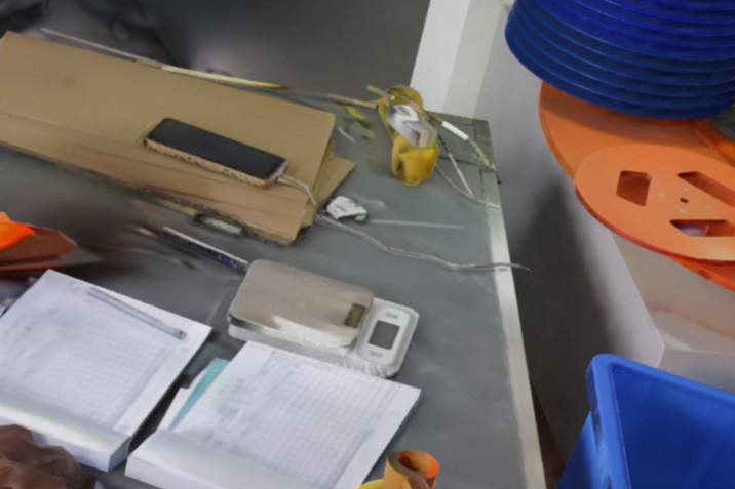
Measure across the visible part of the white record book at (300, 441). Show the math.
True size: about 22.8 cm
Endpoints: (174, 396), (372, 468)
Size in the image = sqrt((372 - 174)^2 + (468 - 396)^2) = 211 px
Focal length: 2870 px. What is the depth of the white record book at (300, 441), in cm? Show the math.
Distance from the camera = focal length * true size / size in the image = 2870 * 22.8 / 211 = 310.1 cm
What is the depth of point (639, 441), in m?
3.373
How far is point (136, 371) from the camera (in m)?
3.092
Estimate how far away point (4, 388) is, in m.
3.002
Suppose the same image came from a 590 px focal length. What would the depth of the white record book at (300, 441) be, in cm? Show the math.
Distance from the camera = focal length * true size / size in the image = 590 * 22.8 / 211 = 63.8 cm
